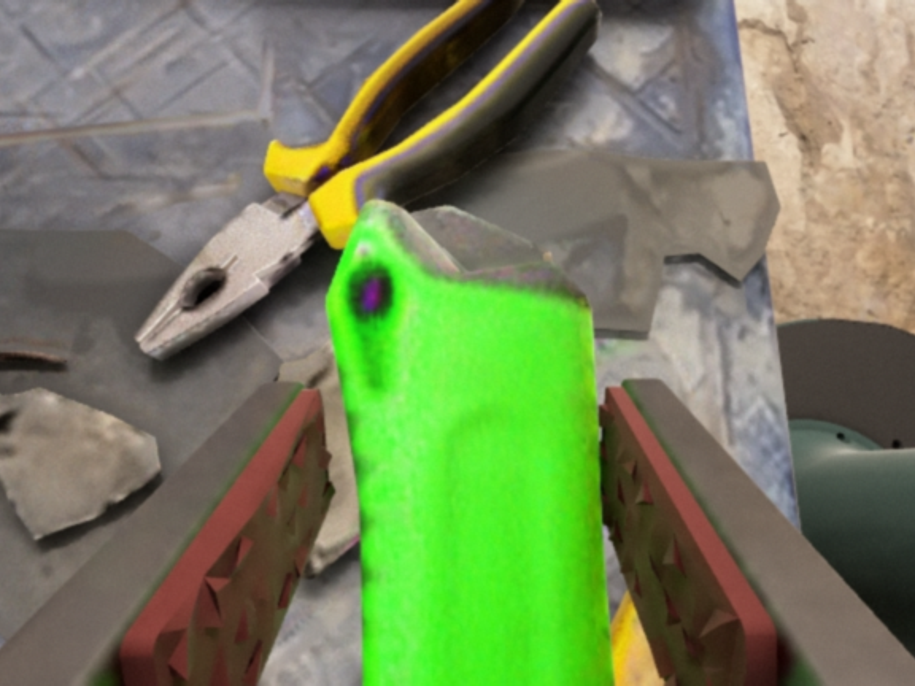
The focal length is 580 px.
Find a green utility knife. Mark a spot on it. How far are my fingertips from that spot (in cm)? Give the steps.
Where the fingertips would meet: at (464, 445), depth ≈ 7.5 cm
Green utility knife: at (469, 407), depth ≈ 7.0 cm
Forward = object depth − fingertip depth = 7.0 − 7.5 = -0.5 cm
Right of the fingertips ≈ 0.1 cm
Down from the fingertips ≈ -0.5 cm
Distance = √(forward² + right² + down²) = √((-0.5)² + 0.1² + (-0.5)²) = 0.7 cm
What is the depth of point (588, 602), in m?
0.06
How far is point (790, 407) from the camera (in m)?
0.62
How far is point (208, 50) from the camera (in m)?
0.21
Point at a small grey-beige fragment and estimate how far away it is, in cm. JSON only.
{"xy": [37, 440], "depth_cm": 17.2}
